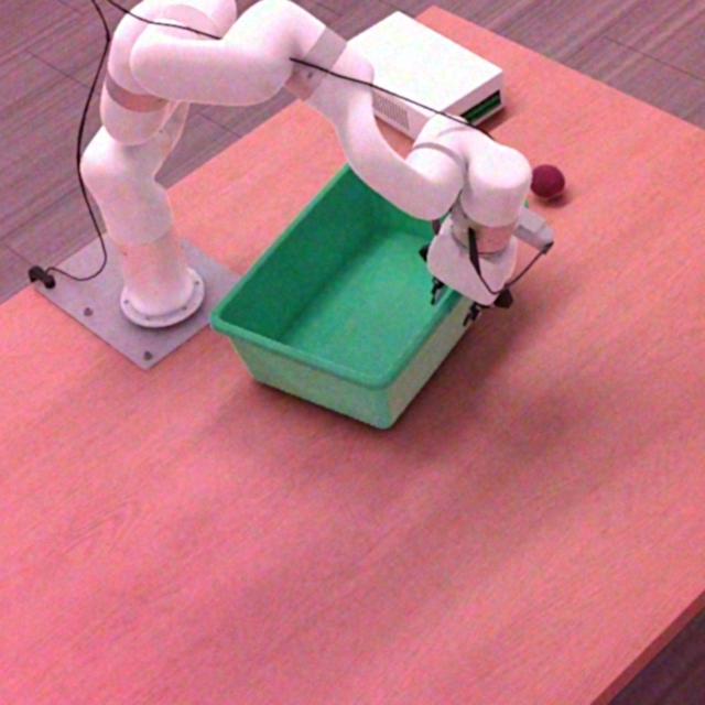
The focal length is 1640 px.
**Next, the distance between the fruit at (553, 180) and the point at (600, 249).**
About 0.14 metres

**Can you tell me whether the fruit at (553, 180) or the point at (314, 624) is closer to the camera?**
The point at (314, 624)

**Now find how far the point at (393, 49) is from the point at (266, 235).**
About 0.41 metres

**What distance is the point at (266, 235) from the camera at?**
About 2.56 metres

**Let me know the depth of the point at (209, 47).**
About 1.93 metres

**Estimate how far from the lens the point at (303, 186) is.**
About 2.63 metres

**Tell me how far into the scene the point at (393, 49) sits, measured from the camera.**
About 2.73 metres

